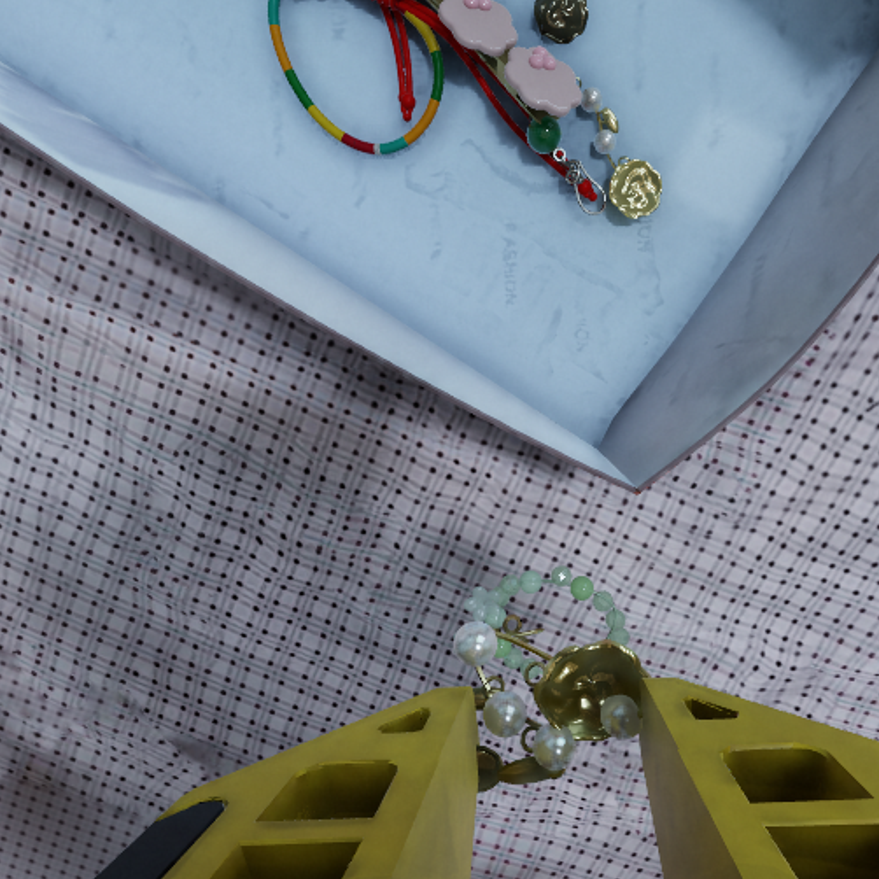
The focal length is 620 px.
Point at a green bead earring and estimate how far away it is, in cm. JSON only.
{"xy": [536, 133], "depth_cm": 17.1}
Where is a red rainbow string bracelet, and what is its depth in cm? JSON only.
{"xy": [419, 13], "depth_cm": 16.8}
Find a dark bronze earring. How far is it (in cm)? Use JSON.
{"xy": [562, 9], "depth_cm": 17.2}
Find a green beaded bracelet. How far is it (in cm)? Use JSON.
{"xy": [494, 615], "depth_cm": 21.2}
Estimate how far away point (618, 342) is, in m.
0.198
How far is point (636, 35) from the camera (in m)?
0.177
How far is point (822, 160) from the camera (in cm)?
17.6
